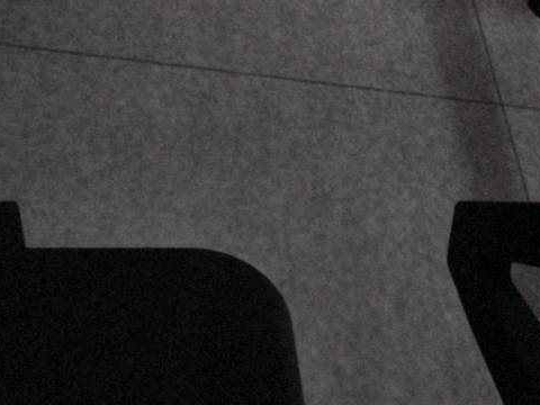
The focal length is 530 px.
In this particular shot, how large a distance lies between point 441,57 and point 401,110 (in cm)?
8.5

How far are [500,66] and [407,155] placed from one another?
0.529 feet

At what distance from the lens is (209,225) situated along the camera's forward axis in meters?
0.38

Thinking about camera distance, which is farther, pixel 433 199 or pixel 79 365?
pixel 433 199

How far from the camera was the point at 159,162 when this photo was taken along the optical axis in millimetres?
390

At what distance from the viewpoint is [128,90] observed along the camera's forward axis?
40.9 centimetres

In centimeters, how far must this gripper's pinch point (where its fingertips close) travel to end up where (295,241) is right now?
28.2

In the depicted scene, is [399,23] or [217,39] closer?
[217,39]

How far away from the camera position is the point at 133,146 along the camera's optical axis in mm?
390

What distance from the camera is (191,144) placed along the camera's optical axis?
1.323 feet

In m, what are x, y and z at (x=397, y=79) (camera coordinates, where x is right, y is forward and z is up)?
(0.115, 0.487, 0.111)

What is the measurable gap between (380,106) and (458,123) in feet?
0.24

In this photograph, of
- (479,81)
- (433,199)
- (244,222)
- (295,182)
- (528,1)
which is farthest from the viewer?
(528,1)

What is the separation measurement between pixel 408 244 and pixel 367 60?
178mm

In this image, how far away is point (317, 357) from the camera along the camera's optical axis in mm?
359

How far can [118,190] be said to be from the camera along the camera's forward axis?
1.220 feet

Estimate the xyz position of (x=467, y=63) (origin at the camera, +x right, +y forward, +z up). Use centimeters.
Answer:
(18.8, 51.9, 13.3)

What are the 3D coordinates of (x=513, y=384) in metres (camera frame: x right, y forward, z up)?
(0.040, 0.090, -0.030)

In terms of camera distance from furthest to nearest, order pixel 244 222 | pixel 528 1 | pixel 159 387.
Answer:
pixel 528 1, pixel 244 222, pixel 159 387

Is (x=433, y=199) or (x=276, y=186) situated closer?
(x=276, y=186)

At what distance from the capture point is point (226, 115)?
42.3 cm

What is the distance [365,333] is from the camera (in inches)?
14.75

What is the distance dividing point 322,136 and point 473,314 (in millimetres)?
344

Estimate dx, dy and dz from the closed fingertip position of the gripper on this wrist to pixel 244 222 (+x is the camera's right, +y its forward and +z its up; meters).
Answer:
(-0.012, 0.276, -0.008)

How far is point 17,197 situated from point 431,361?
308 millimetres

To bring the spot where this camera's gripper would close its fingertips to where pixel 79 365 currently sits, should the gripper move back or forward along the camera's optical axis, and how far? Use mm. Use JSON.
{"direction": "back", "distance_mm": 91}

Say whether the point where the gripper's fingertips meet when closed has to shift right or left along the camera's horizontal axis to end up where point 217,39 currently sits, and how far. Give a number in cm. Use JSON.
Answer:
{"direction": "left", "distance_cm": 3.8}
